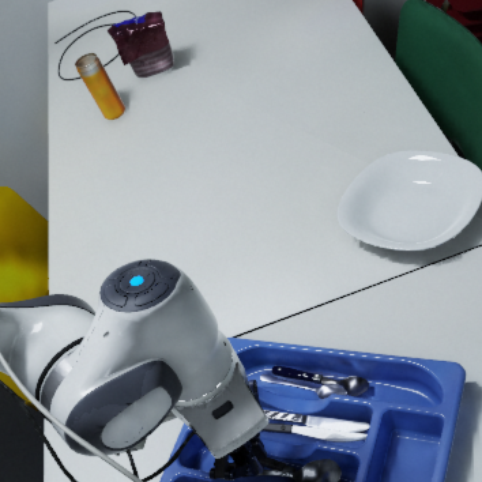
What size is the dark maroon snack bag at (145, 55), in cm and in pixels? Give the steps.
Real size ≈ 14.1 cm
Edge pixels: (133, 18), (152, 76)
Size in the image = sqrt((152 - 133)^2 + (76 - 18)^2) = 61 px
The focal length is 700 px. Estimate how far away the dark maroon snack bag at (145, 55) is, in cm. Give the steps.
Depth = focal length * real size / size in the image = 700 * 14.1 / 61 = 161.8 cm
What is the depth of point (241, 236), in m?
1.198
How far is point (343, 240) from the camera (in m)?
1.119
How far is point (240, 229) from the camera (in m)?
1.209
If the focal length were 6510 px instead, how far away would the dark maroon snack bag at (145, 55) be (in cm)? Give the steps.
Depth = focal length * real size / size in the image = 6510 * 14.1 / 61 = 1504.8 cm
